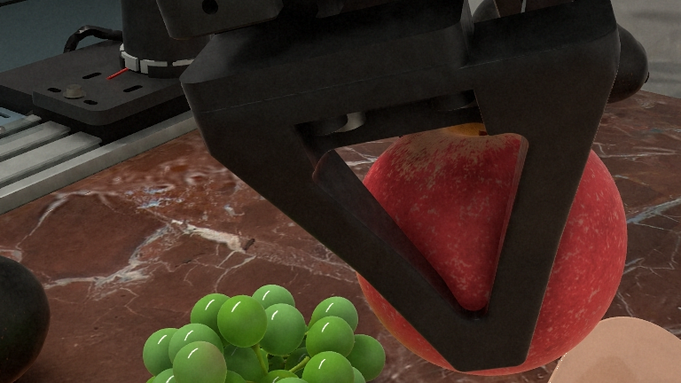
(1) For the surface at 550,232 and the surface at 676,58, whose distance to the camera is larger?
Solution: The surface at 676,58
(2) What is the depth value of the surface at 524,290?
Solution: Around 17.2 cm
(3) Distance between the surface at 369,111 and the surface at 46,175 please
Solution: Around 44.3 cm
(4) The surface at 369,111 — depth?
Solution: Around 15.3 cm
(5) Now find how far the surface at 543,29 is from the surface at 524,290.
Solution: Around 5.3 cm
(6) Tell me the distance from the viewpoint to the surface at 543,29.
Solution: Around 14.0 cm
